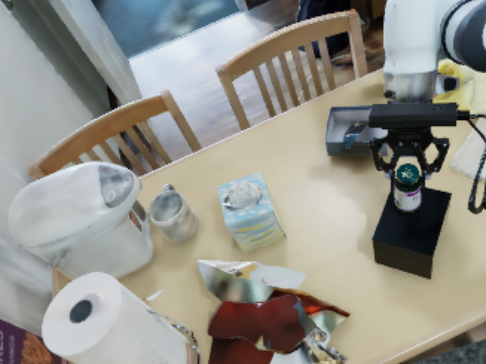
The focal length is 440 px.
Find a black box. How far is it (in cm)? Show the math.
Location: (421, 235)
Opposite edges: (379, 218), (442, 236)
Span in pixels = √((442 − 379)² + (236 − 218)²) = 66 px
Actual span ≈ 12.6 cm
Distance = focal length × actual span ÷ span in pixels = 440 × 12.6 ÷ 66 = 84.0 cm
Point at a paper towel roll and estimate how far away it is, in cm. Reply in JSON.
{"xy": [124, 324], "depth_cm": 70.9}
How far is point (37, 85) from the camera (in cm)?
168.8
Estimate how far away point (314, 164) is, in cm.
115.5
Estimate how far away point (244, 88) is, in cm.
259.5
